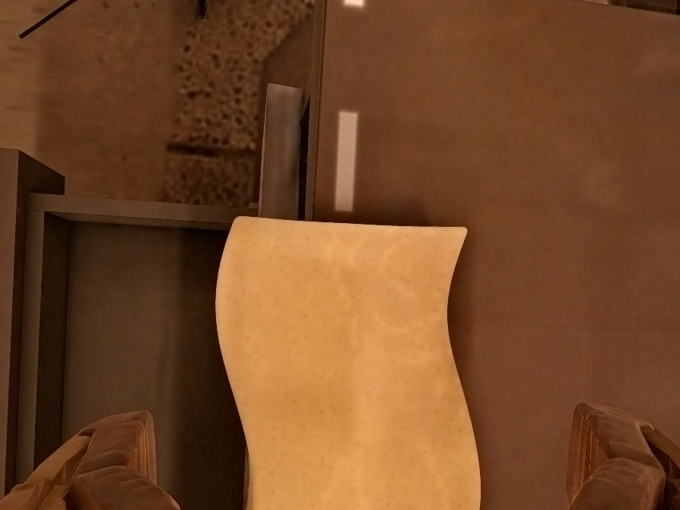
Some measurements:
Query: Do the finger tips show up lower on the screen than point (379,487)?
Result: No.
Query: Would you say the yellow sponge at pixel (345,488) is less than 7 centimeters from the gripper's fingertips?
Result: Yes.
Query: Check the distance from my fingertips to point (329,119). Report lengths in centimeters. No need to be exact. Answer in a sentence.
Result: Point (329,119) sits 11 centimeters from the gripper's fingertips.
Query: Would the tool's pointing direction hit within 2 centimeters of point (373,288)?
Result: No.
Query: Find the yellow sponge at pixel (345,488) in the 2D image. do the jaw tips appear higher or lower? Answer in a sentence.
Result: The jaw tips are higher in the 2D image.
